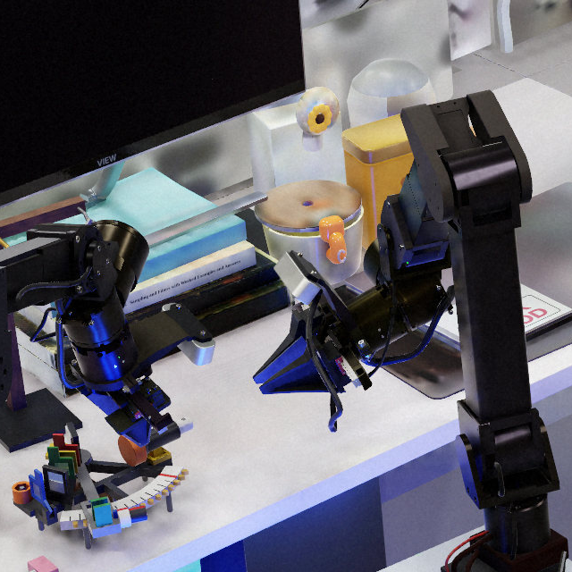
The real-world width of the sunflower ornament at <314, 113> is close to 0.05 m.
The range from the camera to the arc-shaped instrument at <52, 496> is 2.88 m.
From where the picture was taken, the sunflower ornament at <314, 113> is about 3.34 m away.
